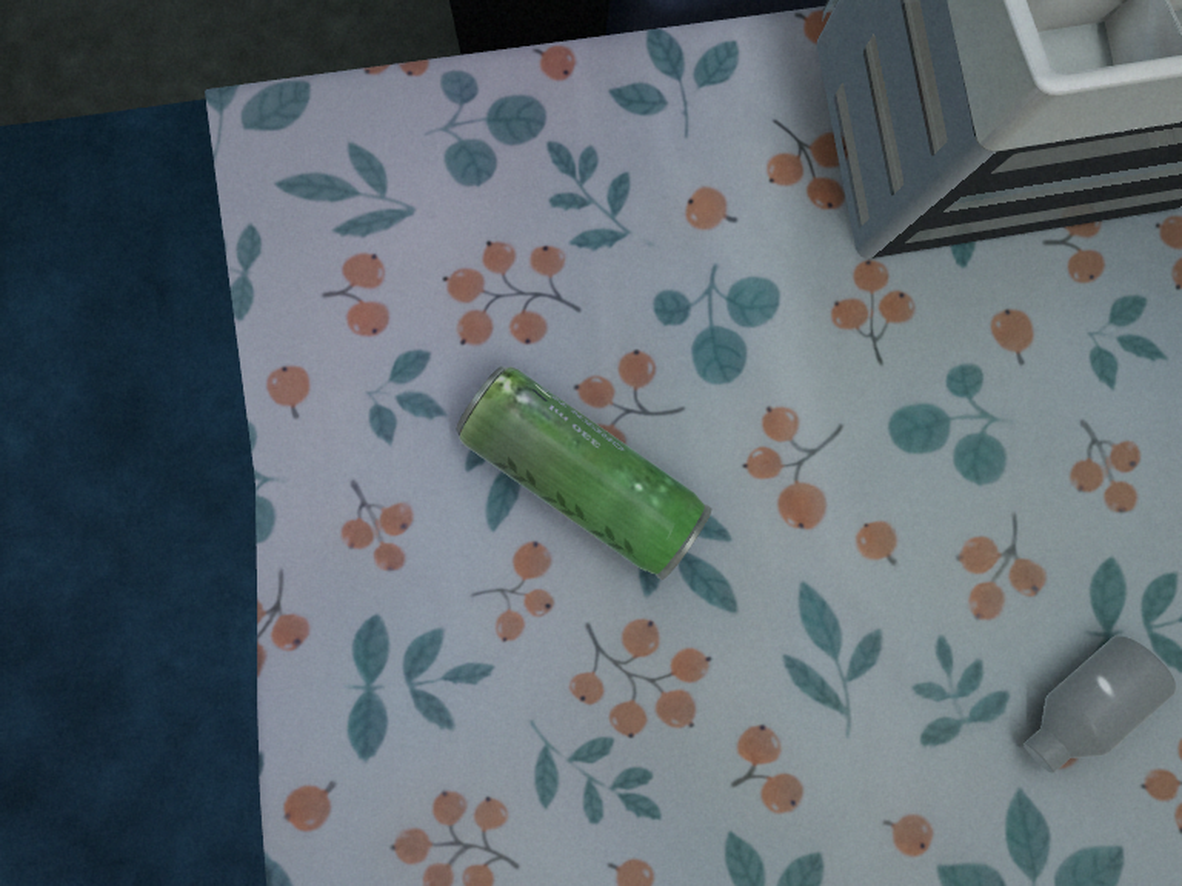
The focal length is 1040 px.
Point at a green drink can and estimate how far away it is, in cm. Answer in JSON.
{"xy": [531, 457], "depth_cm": 58.9}
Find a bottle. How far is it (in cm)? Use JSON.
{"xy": [1075, 712], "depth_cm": 60.0}
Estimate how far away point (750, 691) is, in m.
0.635
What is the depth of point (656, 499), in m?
0.588
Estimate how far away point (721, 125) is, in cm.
66.1
